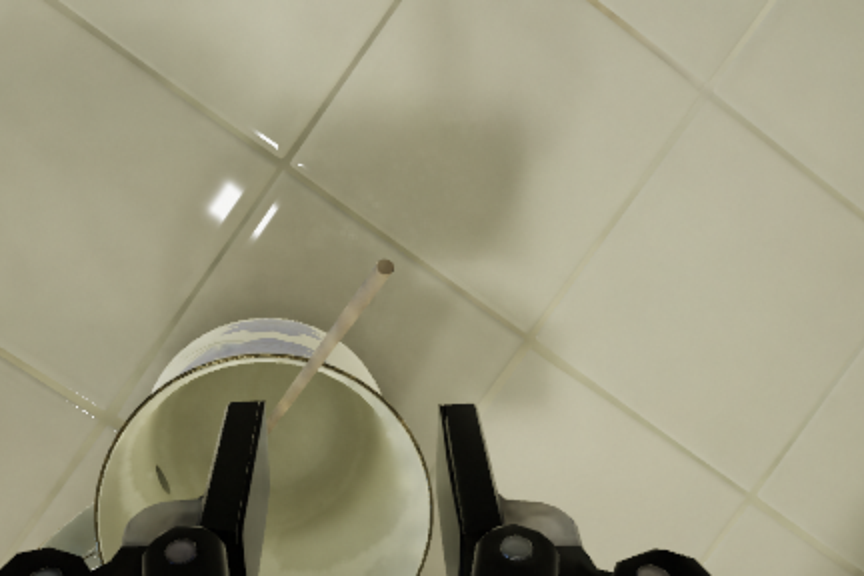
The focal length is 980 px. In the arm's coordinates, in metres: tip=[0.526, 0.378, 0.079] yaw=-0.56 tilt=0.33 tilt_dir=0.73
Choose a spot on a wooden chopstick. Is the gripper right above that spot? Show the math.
Wooden chopstick: pixel (329, 341)
Going straight down, the gripper lands at: (311, 303)
Error right in the image ≈ -0.002 m
Error up in the image ≈ 0.011 m (measured in the arm's xy plane; from this camera angle, the point appears below the landing spot)
Image right, in the arm's axes = (cos(yaw), sin(yaw)) = (cos(-0.56), sin(-0.56)) = (0.847, -0.531)
Image up, in the arm's axes = (-sin(yaw), cos(yaw)) = (0.531, 0.847)
Move = error right × image right + error up × image up = -0.002 × (0.847, -0.531) + 0.011 × (0.531, 0.847) = (0.004, 0.010) m
New position = tip + move = (0.526, 0.378) + (0.004, 0.010) = (0.530, 0.388) m
Distance to move = √(0.004² + 0.010²) = 0.011 m
Lined up (within 0.02 m)? 0.011 < 0.02, so yes
